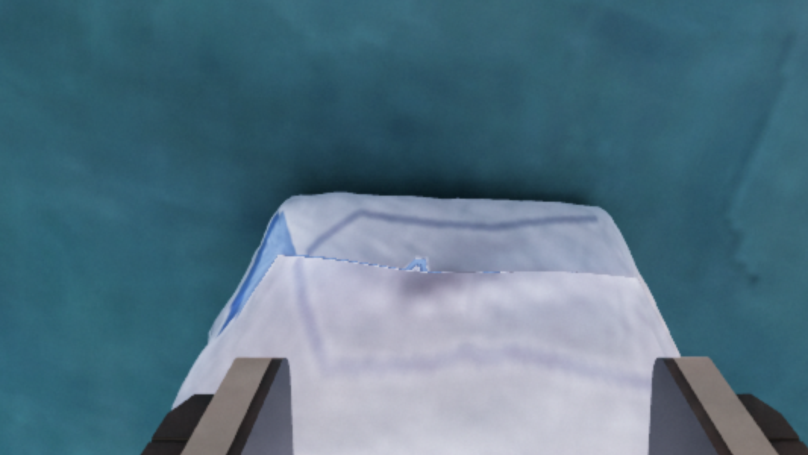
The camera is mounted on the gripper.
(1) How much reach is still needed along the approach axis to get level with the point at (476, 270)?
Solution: about 0.071m
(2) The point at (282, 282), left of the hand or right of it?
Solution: left
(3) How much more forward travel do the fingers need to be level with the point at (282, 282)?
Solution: about 0.067m
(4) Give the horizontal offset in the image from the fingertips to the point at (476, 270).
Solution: right by 0.004m
